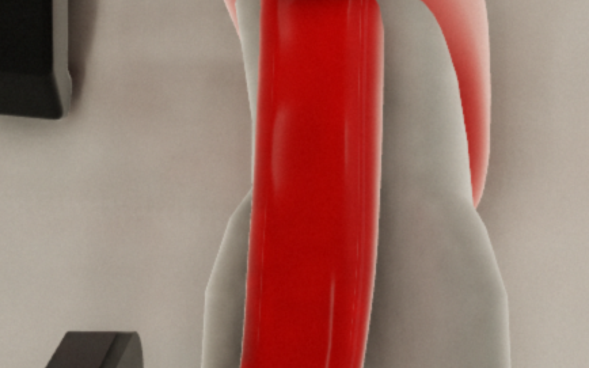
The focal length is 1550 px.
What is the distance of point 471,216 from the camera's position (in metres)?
0.170

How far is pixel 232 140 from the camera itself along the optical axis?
22.0cm

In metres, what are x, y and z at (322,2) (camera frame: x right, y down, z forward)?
(0.003, -0.017, 0.150)

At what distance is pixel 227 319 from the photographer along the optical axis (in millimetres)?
165

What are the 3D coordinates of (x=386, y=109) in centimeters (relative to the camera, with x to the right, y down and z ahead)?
(0.9, -0.8, 16.1)

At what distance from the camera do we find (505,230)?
216mm

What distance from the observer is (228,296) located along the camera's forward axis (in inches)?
6.52

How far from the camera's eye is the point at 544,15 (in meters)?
0.220

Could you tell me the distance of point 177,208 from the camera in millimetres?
218

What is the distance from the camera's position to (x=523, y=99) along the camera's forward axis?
219 millimetres

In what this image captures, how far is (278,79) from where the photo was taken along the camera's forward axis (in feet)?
0.489
